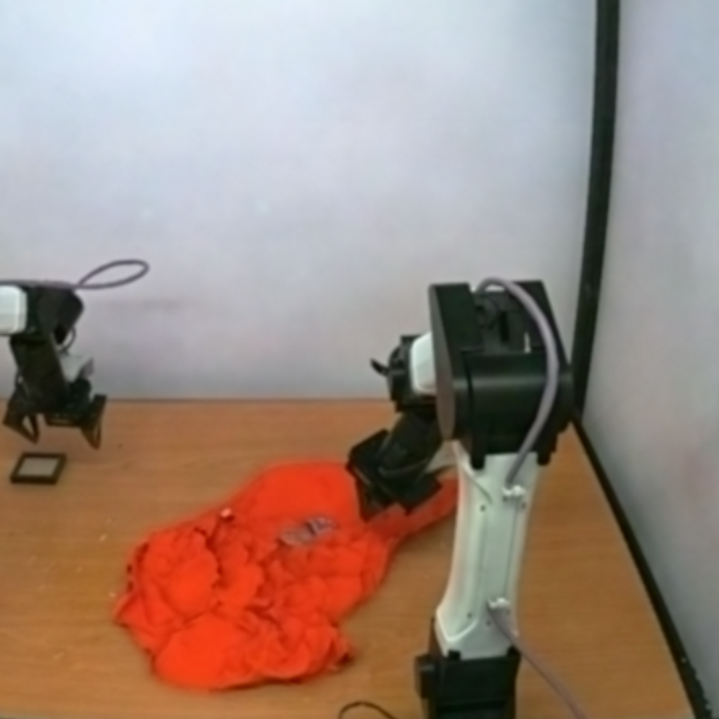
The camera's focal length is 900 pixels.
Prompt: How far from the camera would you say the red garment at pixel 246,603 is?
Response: 986 mm

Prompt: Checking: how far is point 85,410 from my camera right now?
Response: 1140 mm

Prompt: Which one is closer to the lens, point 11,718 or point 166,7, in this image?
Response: point 11,718

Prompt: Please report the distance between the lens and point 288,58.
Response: 1262 mm

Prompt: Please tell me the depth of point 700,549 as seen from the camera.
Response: 1029 mm

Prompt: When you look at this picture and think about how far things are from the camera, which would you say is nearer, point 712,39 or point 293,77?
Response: point 712,39

